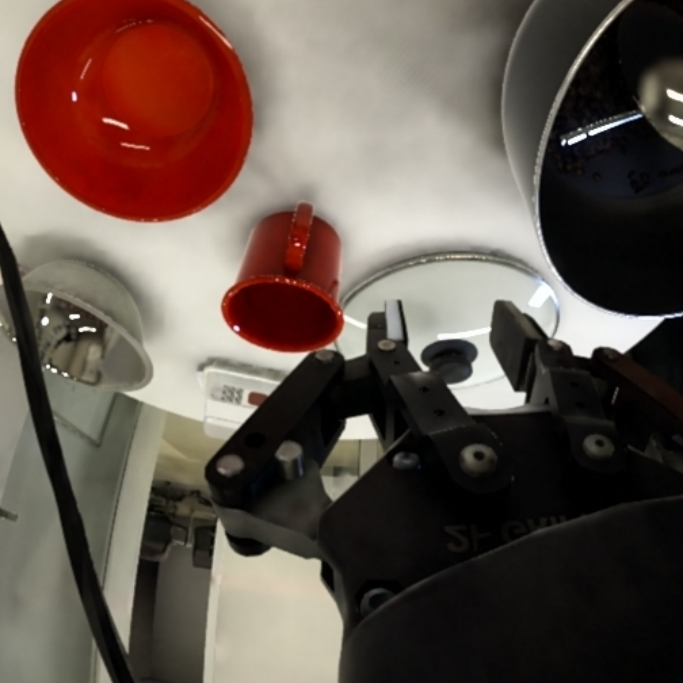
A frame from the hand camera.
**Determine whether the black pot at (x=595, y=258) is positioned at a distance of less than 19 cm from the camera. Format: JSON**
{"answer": false}

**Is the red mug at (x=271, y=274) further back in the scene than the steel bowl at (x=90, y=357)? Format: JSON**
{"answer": false}

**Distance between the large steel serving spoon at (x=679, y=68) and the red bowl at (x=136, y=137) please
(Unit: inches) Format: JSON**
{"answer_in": 14.0}

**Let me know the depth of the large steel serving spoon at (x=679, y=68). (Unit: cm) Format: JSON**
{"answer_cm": 13.7}

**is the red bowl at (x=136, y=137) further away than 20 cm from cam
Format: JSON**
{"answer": true}

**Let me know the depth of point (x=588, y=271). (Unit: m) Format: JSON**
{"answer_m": 0.248}

